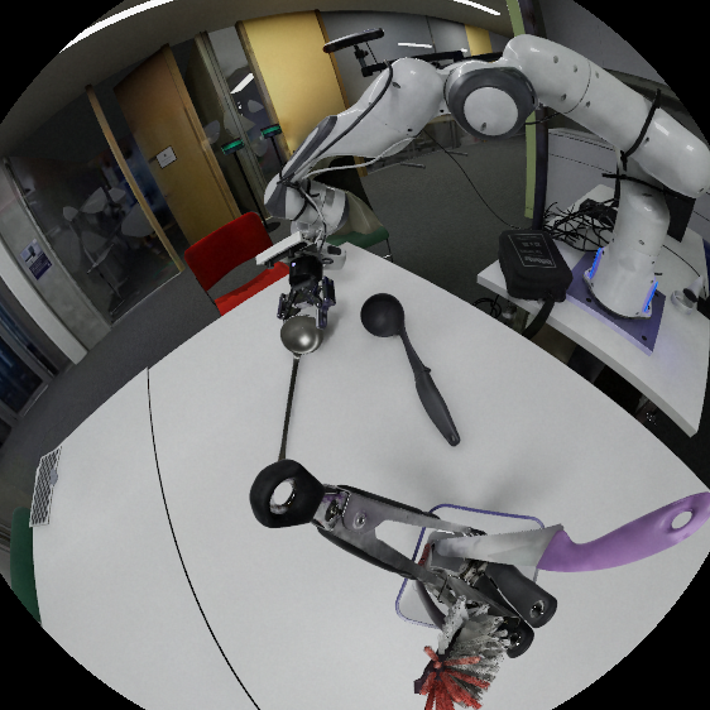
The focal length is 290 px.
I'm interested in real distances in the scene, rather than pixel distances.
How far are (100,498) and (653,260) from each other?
129.1 centimetres

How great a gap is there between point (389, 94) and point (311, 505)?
454mm

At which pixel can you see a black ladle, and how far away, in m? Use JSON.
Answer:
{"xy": [379, 306], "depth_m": 0.575}

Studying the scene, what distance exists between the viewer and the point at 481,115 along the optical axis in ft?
0.75

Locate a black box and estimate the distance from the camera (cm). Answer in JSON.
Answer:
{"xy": [522, 267], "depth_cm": 48.0}

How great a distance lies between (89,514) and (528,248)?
1.23m

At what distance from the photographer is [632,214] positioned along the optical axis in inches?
10.99

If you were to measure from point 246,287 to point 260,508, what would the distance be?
5.072 feet

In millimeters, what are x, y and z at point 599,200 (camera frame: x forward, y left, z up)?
(760, -1036, 640)

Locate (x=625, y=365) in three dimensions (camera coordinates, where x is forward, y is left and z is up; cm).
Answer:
(36.3, -50.6, -2.4)

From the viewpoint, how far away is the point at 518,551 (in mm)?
175

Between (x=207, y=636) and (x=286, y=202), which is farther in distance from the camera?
(x=286, y=202)

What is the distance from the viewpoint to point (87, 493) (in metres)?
0.45

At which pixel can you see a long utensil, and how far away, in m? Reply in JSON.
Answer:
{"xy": [351, 528], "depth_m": 0.104}

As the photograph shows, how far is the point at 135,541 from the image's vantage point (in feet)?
1.20

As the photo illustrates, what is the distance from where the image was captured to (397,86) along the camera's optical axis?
264mm

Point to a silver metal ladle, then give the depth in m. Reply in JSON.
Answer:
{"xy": [293, 326], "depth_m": 0.588}

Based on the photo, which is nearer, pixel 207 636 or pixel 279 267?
pixel 207 636

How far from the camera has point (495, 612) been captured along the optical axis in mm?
122

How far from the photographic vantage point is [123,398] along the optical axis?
650mm

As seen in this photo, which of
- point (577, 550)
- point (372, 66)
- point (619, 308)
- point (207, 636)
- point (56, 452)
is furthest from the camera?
point (56, 452)
